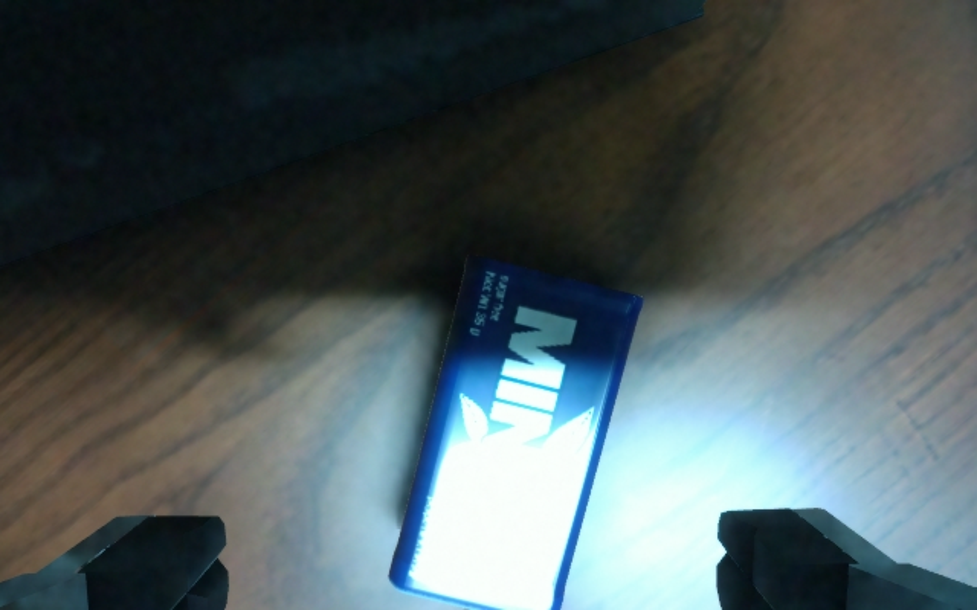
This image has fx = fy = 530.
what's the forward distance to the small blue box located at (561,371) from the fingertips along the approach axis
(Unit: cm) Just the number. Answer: 3.1
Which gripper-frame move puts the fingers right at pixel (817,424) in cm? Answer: right 8.9; up 0.3; forward 5.2
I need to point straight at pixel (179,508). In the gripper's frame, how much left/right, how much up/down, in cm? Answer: left 7.9; down 2.0
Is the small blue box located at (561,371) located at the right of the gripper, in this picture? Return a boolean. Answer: true
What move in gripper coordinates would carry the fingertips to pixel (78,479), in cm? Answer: left 10.5; down 1.2; forward 5.4
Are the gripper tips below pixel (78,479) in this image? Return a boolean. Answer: true
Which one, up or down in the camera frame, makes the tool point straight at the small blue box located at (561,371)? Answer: up
